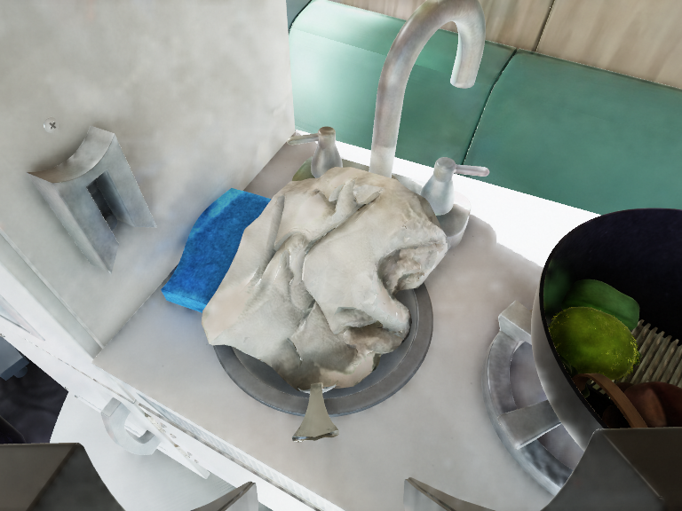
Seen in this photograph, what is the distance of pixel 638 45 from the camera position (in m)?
1.217

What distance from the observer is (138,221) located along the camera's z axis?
0.847ft

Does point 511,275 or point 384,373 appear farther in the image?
point 511,275

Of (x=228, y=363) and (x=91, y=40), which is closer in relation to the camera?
(x=91, y=40)

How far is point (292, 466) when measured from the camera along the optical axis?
0.252 m

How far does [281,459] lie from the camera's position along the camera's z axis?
253 millimetres

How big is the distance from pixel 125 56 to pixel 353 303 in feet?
0.682

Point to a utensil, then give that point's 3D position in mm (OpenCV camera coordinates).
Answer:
(314, 424), at (-13, 82, 208)

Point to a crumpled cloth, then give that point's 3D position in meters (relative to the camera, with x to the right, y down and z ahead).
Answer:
(327,307), at (-0.011, 0.038, 0.310)

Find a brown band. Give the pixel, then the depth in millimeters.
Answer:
(620, 397), 217 millimeters

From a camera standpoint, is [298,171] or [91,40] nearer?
[91,40]

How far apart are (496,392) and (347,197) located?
0.531 feet

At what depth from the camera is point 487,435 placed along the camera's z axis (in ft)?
0.878

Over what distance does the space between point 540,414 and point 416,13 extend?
253 millimetres

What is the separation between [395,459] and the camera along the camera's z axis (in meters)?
0.257

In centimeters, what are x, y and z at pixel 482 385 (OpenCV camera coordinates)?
(9.0, 8.4, 28.5)

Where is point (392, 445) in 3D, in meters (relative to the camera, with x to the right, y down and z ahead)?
(0.030, 0.115, 0.261)

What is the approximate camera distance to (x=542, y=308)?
8.52 inches

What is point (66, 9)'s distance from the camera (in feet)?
0.633
